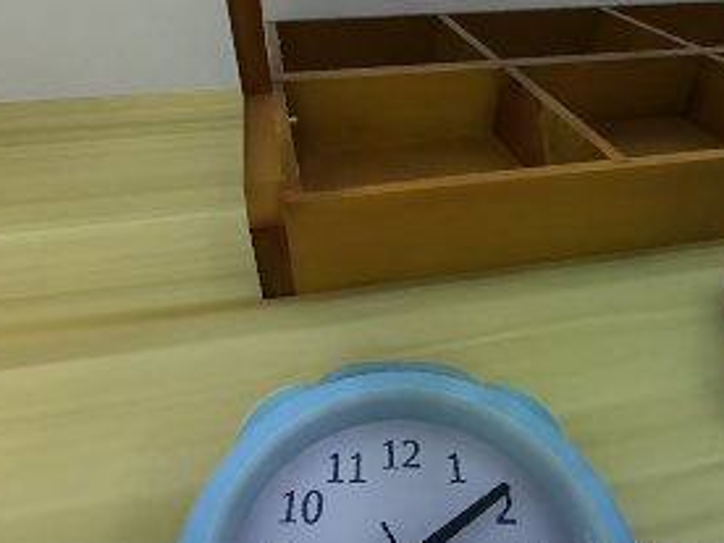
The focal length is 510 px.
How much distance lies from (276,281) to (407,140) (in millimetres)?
148

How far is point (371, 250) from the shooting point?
0.654ft

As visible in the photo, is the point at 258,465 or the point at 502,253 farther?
the point at 502,253

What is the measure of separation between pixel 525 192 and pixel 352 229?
6.8 centimetres

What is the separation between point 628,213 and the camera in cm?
21.1

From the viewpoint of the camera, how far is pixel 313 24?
38.6cm

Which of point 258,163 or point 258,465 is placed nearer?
point 258,465

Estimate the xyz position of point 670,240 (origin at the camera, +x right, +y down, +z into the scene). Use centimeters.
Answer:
(14.0, -1.4, 22.5)

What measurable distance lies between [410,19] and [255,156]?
25.0cm

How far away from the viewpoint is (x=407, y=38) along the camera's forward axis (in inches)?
15.79

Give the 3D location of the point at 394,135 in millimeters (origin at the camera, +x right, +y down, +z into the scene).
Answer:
(21, -81, 306)

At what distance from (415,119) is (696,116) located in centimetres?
18.0

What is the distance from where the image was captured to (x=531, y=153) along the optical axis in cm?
26.8

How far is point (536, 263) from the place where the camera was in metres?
0.219

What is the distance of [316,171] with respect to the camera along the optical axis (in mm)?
279

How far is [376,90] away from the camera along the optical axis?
11.34 inches
